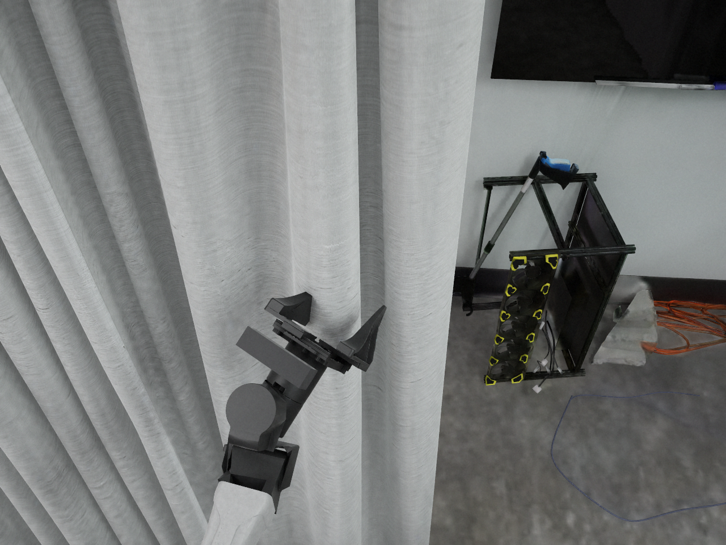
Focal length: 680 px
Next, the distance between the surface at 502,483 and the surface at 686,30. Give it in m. 1.41
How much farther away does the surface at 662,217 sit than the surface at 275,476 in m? 1.53
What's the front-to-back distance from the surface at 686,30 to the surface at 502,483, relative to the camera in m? 0.36
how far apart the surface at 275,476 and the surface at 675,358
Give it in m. 2.09
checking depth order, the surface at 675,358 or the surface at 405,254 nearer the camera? surface at 405,254
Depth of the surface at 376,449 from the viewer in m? 1.40
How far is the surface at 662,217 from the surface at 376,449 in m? 1.46
